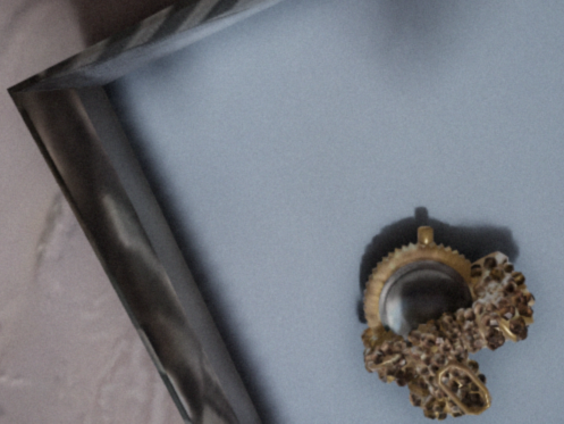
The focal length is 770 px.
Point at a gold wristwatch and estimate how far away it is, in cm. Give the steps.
Location: (421, 350)
Edges: (365, 283), (493, 350)
Size in pixels = √((493 - 365)² + (350 - 283)²) = 144 px
Real size ≈ 3.1 cm
Depth = focal length · real size / size in pixels = 770 · 3.1 / 144 = 16.6 cm
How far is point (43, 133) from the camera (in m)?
0.14
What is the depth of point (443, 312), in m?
0.17
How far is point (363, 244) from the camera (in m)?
0.18
